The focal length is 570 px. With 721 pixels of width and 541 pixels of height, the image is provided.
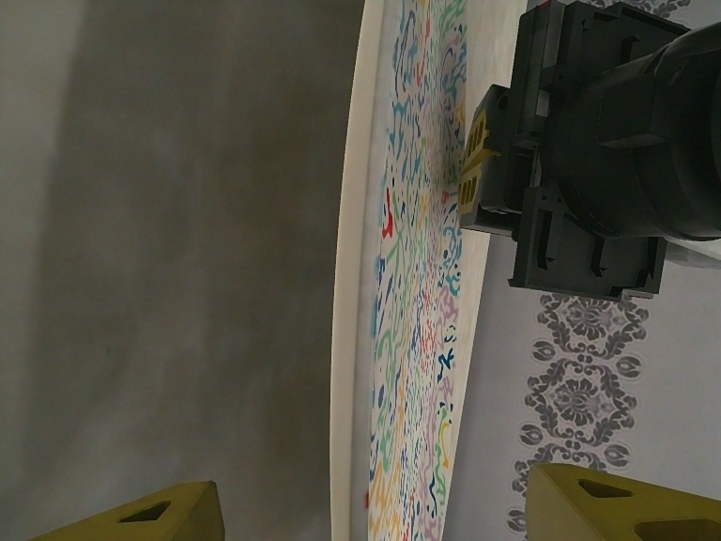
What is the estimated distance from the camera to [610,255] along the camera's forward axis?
205 mm

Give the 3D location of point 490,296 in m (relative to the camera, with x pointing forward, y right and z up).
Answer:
(0.431, 0.098, -0.019)

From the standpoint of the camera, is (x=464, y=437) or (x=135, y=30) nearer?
(x=135, y=30)

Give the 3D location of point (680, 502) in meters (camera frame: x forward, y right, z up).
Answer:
(0.072, 0.040, -0.029)

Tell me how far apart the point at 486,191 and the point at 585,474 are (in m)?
0.144

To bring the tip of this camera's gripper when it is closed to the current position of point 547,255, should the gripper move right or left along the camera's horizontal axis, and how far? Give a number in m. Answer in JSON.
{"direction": "right", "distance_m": 0.059}

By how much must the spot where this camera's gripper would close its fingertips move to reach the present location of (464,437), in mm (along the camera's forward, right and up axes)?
(330, 73, -87)

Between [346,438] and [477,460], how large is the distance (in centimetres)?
38.2

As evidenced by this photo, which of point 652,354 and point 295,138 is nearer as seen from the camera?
point 295,138

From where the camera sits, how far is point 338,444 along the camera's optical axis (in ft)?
0.232

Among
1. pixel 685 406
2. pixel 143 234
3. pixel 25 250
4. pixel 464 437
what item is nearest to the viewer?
pixel 25 250

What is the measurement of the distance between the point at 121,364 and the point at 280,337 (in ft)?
0.184

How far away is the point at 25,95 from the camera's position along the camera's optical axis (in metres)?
0.085

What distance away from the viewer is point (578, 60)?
0.195 metres

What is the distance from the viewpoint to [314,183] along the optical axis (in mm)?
166

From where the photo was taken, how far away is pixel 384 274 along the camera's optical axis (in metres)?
0.122

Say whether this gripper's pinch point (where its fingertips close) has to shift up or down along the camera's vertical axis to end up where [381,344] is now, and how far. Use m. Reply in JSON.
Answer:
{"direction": "up", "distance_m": 0.020}

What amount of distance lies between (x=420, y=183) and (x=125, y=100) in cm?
9.6

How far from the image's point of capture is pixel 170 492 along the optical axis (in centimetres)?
8.2

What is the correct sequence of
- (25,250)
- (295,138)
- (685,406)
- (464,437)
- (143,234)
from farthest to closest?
1. (464,437)
2. (685,406)
3. (295,138)
4. (143,234)
5. (25,250)

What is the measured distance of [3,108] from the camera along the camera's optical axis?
0.270 ft

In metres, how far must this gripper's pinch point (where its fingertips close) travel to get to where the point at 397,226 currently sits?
0.063

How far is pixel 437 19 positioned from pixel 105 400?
17.1cm

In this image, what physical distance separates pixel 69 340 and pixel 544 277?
5.86 inches

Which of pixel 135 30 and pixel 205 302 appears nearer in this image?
pixel 135 30

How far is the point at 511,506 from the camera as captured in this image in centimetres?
40.4

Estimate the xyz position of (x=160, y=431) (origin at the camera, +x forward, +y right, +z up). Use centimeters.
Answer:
(12.0, -4.2, -3.4)
